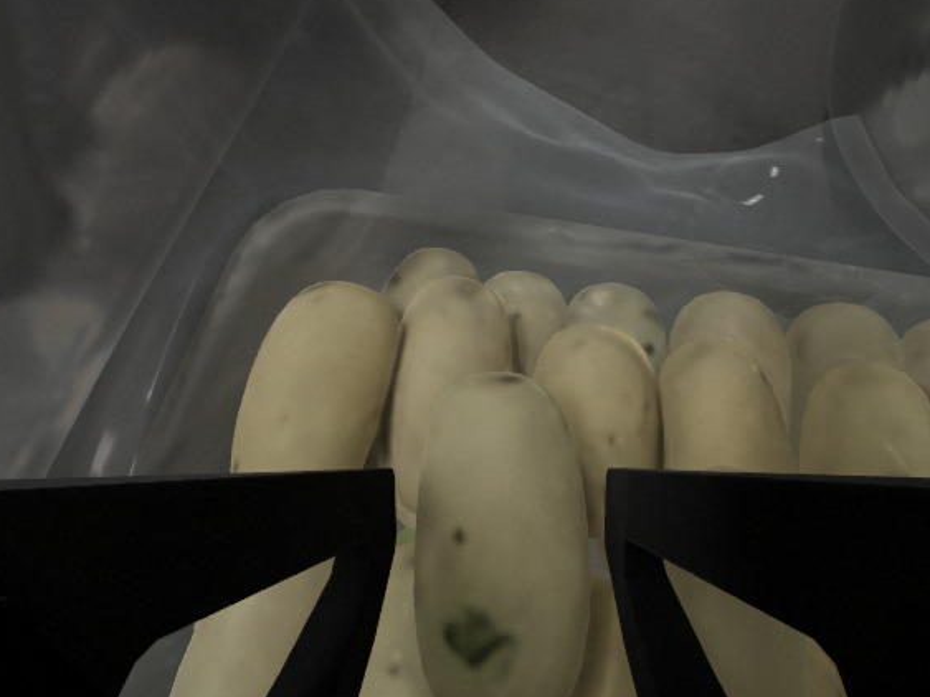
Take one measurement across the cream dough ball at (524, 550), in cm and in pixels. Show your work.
Actual span ≈ 2.9 cm
Opposite edges: (415, 550), (589, 550)
Span in pixels = 589 - 415 = 174 px
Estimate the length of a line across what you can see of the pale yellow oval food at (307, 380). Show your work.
Actual span ≈ 3.1 cm
Opposite edges: (253, 368), (384, 399)
Span in pixels = √((384 - 253)² + (399 - 368)²) = 135 px
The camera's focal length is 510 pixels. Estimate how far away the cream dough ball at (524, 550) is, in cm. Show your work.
Depth = focal length · actual span / span in pixels = 510 · 2.9 / 174 = 8.5 cm
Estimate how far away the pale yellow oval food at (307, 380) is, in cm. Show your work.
Depth = focal length · actual span / span in pixels = 510 · 3.1 / 135 = 11.7 cm
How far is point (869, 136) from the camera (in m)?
0.16
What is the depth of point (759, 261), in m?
0.16
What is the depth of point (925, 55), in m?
0.13
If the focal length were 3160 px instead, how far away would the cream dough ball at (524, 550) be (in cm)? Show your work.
Depth = focal length · actual span / span in pixels = 3160 · 2.9 / 174 = 52.7 cm
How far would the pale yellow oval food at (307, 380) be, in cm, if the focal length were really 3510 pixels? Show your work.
Depth = focal length · actual span / span in pixels = 3510 · 3.1 / 135 = 80.6 cm
